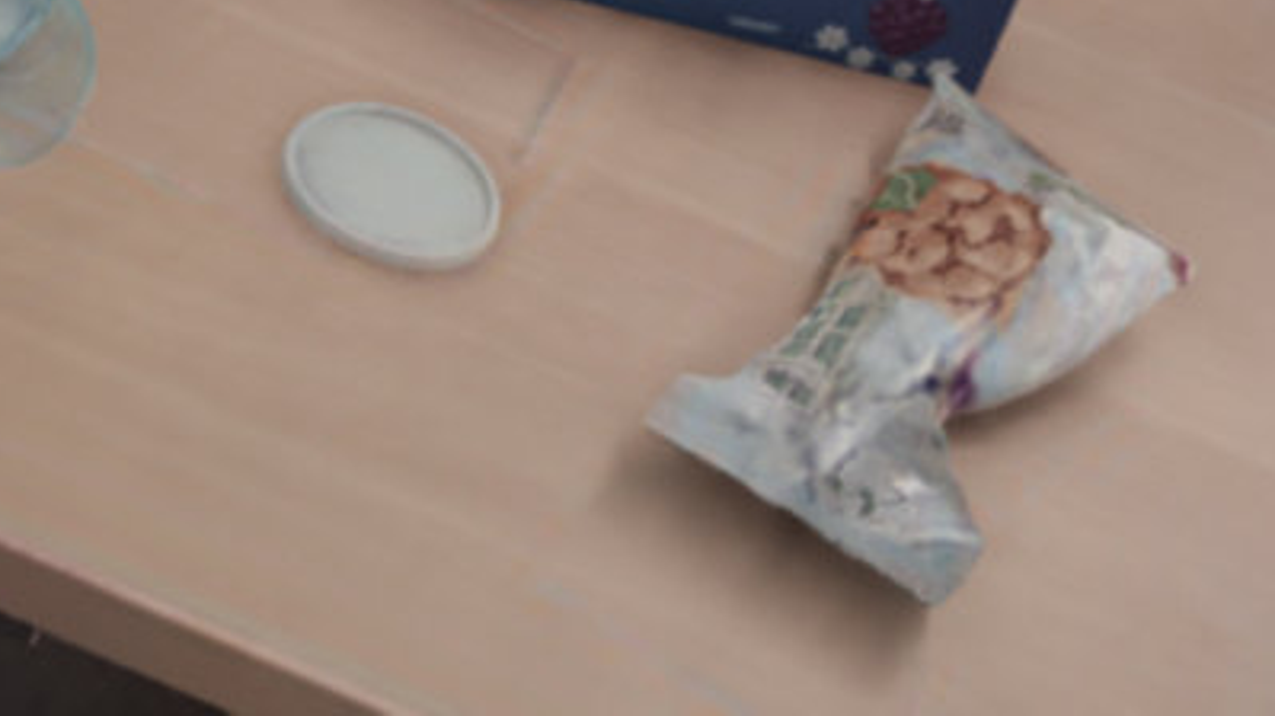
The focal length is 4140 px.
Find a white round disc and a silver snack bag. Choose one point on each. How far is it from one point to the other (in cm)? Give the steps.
White round disc: at (381, 186), depth: about 127.1 cm
Silver snack bag: at (848, 433), depth: about 119.8 cm
Offset across the image: about 15.5 cm
Depth offset = 127.1 - 119.8 = 7.3 cm
Distance = sqrt(offset across the image^2 + depth offset^2) = sqrt(15.5^2 + 7.3^2) = 17.1 cm
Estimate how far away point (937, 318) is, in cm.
124.6
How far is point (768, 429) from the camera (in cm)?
118.8
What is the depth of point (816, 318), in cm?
123.8
